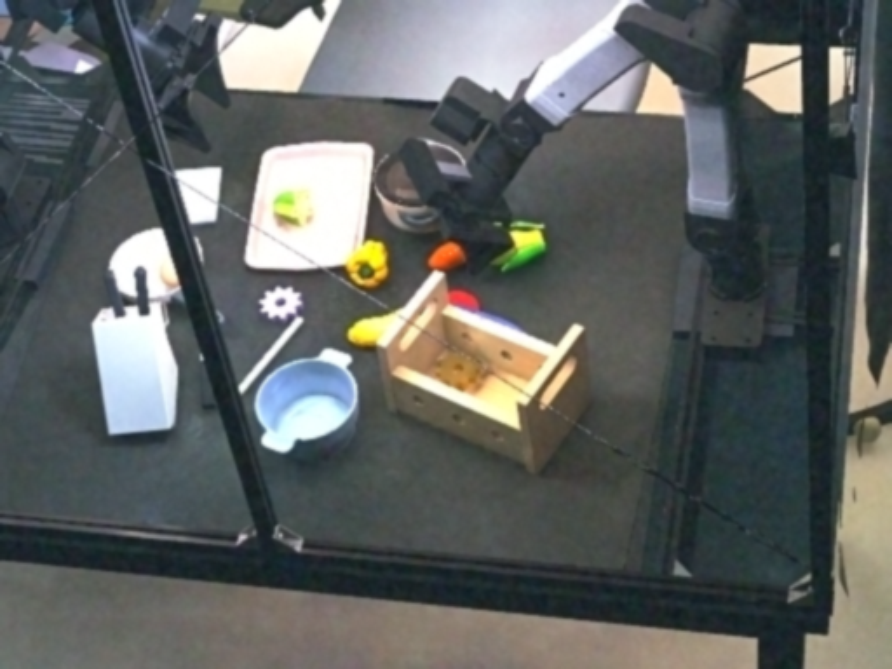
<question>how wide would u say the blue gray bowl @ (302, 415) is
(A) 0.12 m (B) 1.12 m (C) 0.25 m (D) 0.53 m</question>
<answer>A</answer>
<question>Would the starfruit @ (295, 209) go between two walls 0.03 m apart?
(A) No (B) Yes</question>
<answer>A</answer>
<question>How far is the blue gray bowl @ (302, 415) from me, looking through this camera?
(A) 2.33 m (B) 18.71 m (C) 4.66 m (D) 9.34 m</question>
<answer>A</answer>
